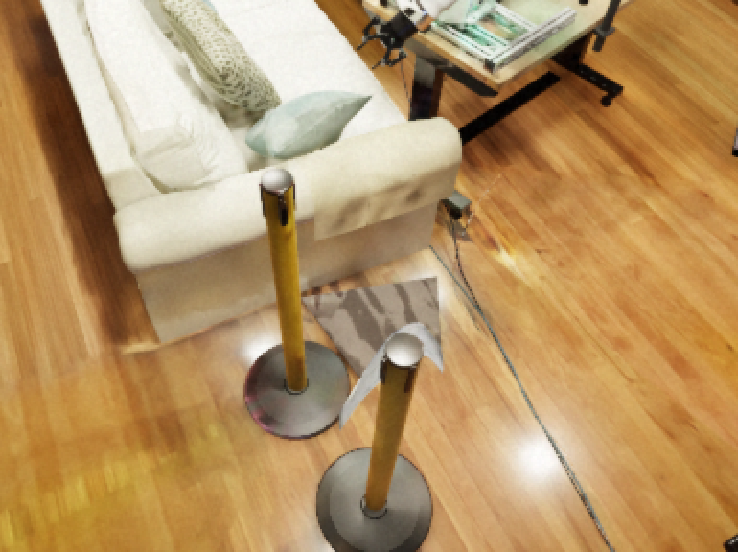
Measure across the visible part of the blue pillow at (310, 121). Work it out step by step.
True size ≈ 38.9 cm
Endpoints: (249, 145), (369, 99)
Apparent size = √((369 - 249)² + (145 - 99)²) = 129 px
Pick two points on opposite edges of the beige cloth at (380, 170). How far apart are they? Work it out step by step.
True size ≈ 28.2 cm
Endpoints: (368, 132), (396, 216)
Apparent size = √((396 - 368)² + (216 - 132)²) = 89 px
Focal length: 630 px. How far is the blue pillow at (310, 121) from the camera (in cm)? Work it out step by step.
Distance from the camera = focal length × true size / apparent size = 630 × 38.9 / 129 = 190.0 cm
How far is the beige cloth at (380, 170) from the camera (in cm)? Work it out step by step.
Distance from the camera = focal length × true size / apparent size = 630 × 28.2 / 89 = 199.6 cm
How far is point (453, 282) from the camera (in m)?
2.376
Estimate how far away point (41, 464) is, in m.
1.969
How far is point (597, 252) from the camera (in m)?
2.471
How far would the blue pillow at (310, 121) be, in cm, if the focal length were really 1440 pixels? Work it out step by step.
Distance from the camera = focal length × true size / apparent size = 1440 × 38.9 / 129 = 434.2 cm
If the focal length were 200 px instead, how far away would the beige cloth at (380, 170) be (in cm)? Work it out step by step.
Distance from the camera = focal length × true size / apparent size = 200 × 28.2 / 89 = 63.4 cm
